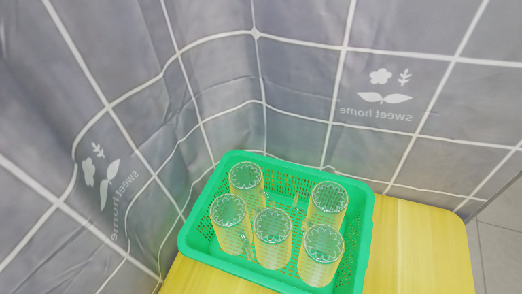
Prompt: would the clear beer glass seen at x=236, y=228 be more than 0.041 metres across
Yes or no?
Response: Yes.

